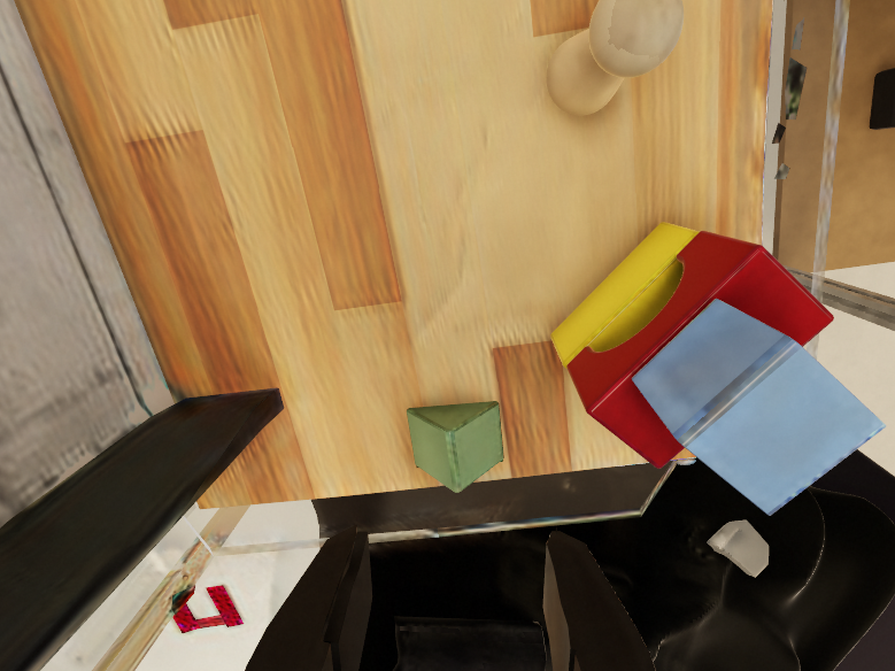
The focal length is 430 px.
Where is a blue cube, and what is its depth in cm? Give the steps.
Pixel: (754, 407)
Edge pixels: (703, 461), (806, 351)
Apparent size = √((806 - 703)² + (461 - 351)²) = 151 px
Real size ≈ 2.9 cm
Depth = focal length × real size / apparent size = 430 × 2.9 / 151 = 8.3 cm
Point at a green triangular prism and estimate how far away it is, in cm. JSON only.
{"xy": [440, 439], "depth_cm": 17.0}
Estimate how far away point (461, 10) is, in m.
0.141
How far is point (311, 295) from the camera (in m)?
0.171
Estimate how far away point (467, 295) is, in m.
0.169
